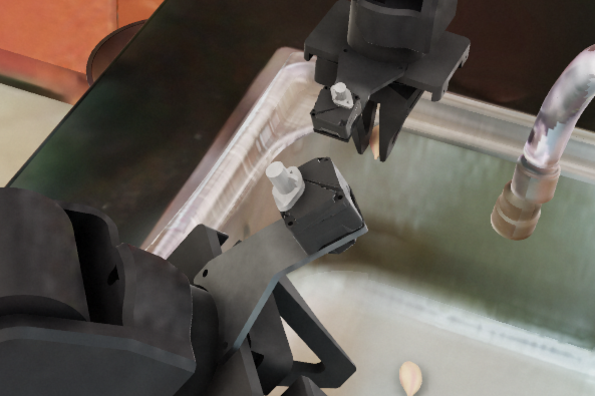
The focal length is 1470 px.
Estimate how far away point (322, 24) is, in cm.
102.8
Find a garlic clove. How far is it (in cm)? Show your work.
Pixel: (411, 386)
Edge pixels: (403, 362), (417, 389)
Apparent size = √((417 − 403)² + (389 − 362)²) = 30 px
Real size ≈ 2.6 cm
Distance = focal length × real size ÷ apparent size = 1470 × 2.6 ÷ 30 = 127.4 cm
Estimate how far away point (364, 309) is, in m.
1.264
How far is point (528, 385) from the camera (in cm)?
121.9
